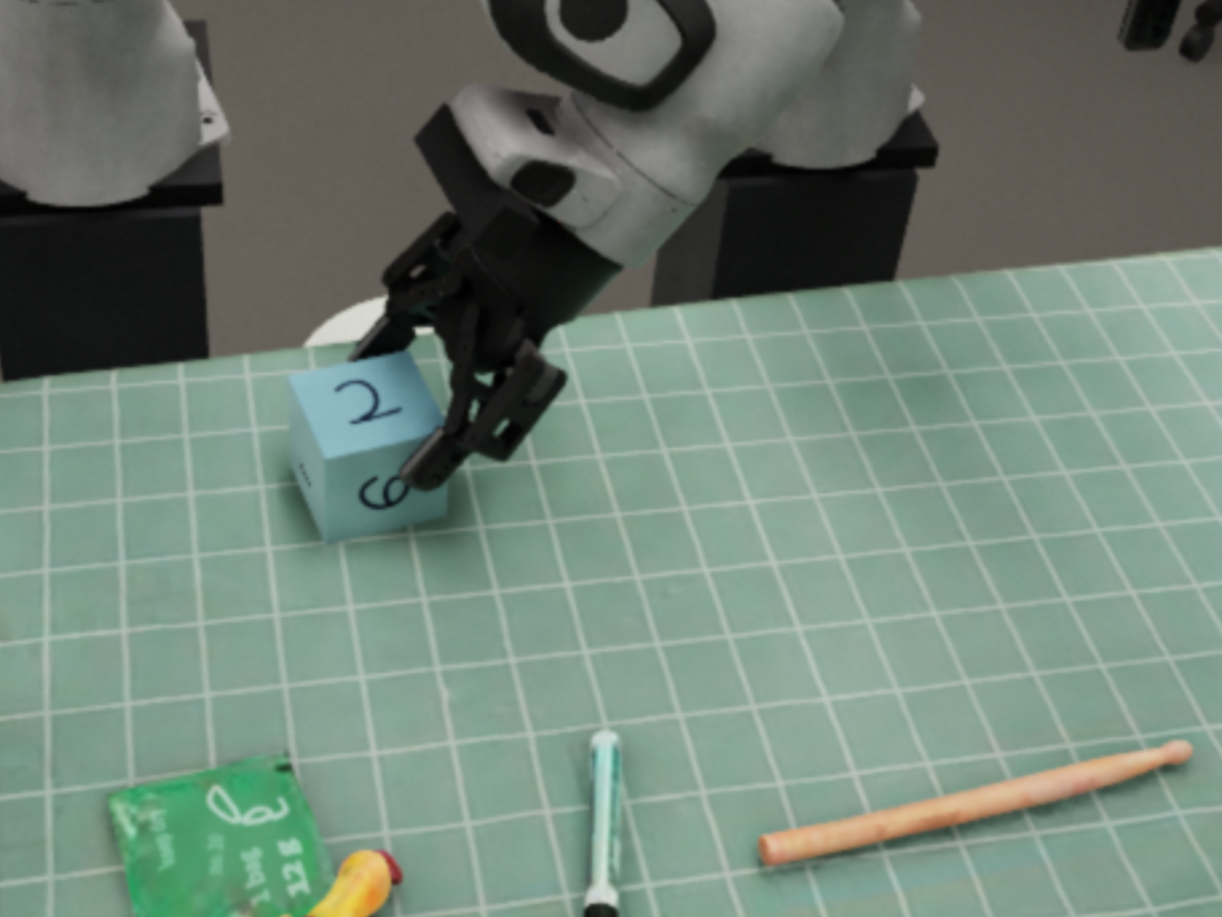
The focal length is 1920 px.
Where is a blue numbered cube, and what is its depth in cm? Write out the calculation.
Location: (371, 416)
Edges: (350, 362), (385, 530)
Size in pixels = sqrt((385 - 350)**2 + (530 - 362)**2) = 172 px
Physical size ~ 9.4 cm
Distance from the camera = focal length * physical size / size in pixels = 1920 * 9.4 / 172 = 104.9 cm
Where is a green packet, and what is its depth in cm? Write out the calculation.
Location: (253, 824)
Edges: (128, 882), (321, 833)
Size in pixels = sqrt((321 - 128)**2 + (882 - 833)**2) = 199 px
Physical size ~ 9.0 cm
Distance from the camera = focal length * physical size / size in pixels = 1920 * 9.0 / 199 = 86.8 cm
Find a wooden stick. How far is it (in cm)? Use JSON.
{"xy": [1108, 765], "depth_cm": 95.5}
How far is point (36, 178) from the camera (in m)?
1.229
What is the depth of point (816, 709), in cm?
98.6
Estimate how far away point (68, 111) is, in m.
1.203
